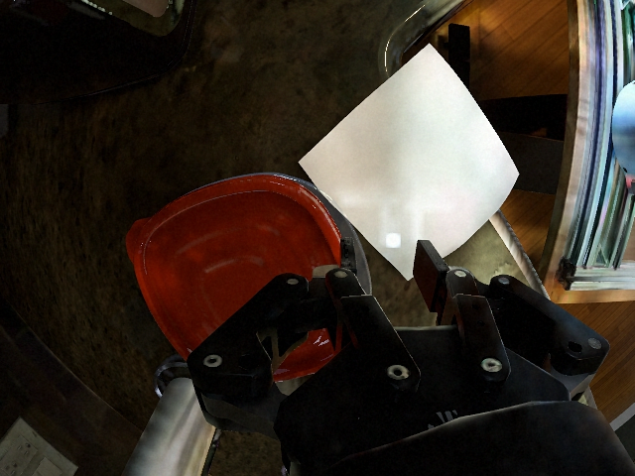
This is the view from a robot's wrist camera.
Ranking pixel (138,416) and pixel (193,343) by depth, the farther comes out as pixel (138,416).
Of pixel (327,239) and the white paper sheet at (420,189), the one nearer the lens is pixel (327,239).
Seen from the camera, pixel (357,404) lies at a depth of 7.0cm.
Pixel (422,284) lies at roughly 15.4cm from the camera.
